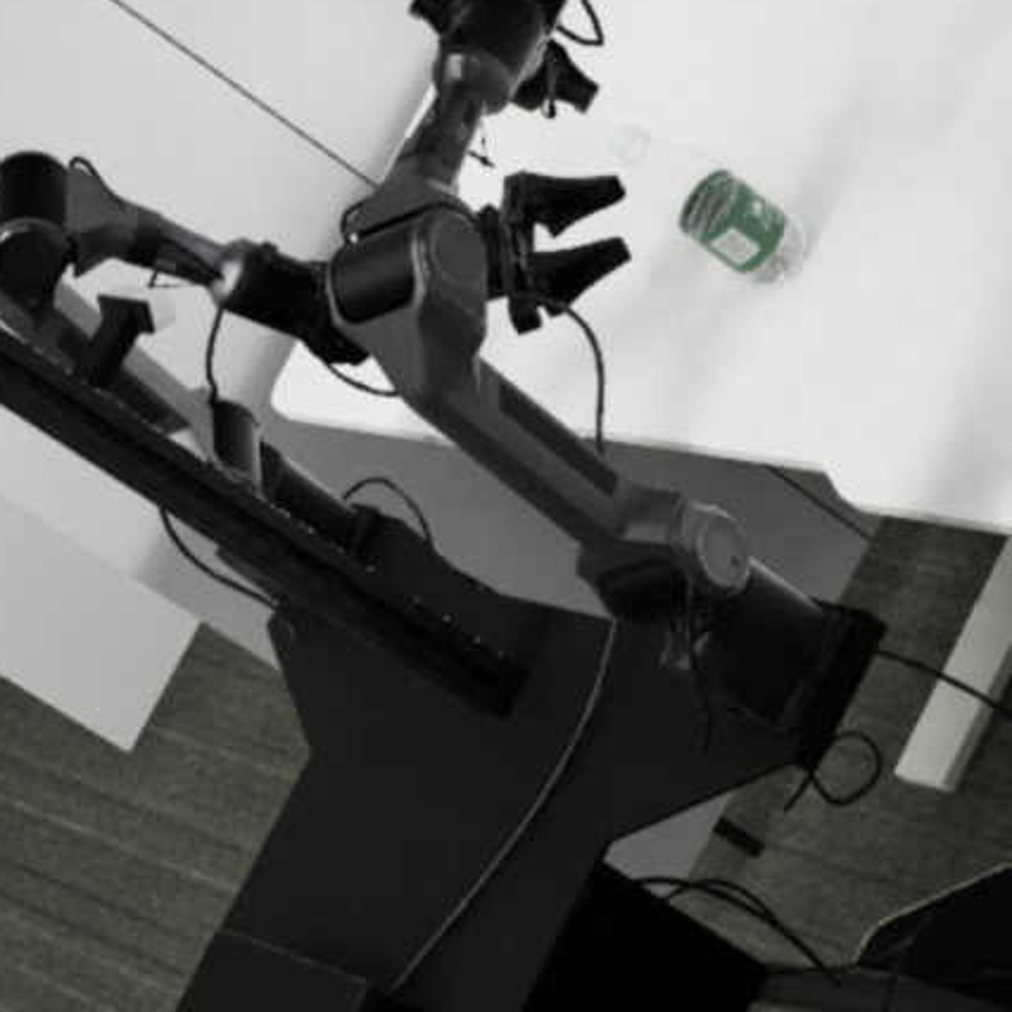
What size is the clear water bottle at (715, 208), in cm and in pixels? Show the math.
True size ≈ 17.8 cm
Edge pixels: (611, 130), (795, 268)
Size in pixels = √((795 - 611)² + (268 - 130)²) = 230 px
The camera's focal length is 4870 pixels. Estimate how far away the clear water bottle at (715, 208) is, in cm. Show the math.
Distance = focal length · true size / size in pixels = 4870 · 17.8 / 230 = 376.9 cm
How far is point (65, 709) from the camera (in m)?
5.46
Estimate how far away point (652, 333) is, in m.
3.75
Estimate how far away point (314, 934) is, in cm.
362.7
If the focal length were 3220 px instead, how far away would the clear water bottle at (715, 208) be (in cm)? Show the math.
Distance = focal length · true size / size in pixels = 3220 · 17.8 / 230 = 249.2 cm
